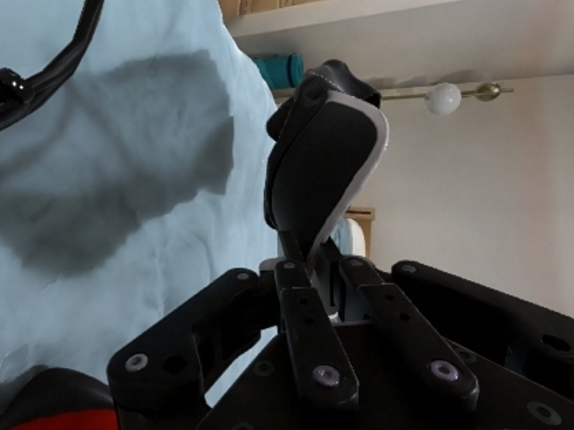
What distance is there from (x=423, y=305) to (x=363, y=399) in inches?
2.67

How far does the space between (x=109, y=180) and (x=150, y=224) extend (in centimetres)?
7.9

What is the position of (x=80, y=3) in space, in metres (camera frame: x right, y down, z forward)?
(-0.147, -0.150, 0.198)

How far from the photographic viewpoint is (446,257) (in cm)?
194.2

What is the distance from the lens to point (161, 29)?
10.55 inches

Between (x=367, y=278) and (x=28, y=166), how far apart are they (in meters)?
0.22

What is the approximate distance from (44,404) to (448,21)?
194.3 centimetres

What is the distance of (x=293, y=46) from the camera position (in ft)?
5.79

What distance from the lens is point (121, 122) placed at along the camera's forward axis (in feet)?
0.87

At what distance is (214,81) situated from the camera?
0.37 m

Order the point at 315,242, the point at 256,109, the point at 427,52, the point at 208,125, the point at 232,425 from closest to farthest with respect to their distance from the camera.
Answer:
the point at 232,425 → the point at 315,242 → the point at 208,125 → the point at 256,109 → the point at 427,52

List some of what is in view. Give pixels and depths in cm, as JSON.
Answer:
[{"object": "light fixture", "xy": [438, 96], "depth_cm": 164.9}]

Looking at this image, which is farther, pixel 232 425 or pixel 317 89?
pixel 317 89

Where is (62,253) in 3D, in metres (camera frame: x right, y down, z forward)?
(-0.170, 0.027, 0.221)

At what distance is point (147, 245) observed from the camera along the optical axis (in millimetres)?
320

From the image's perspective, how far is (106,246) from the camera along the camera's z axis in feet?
0.85

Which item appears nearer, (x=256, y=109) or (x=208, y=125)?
(x=208, y=125)

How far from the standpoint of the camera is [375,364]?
0.277ft
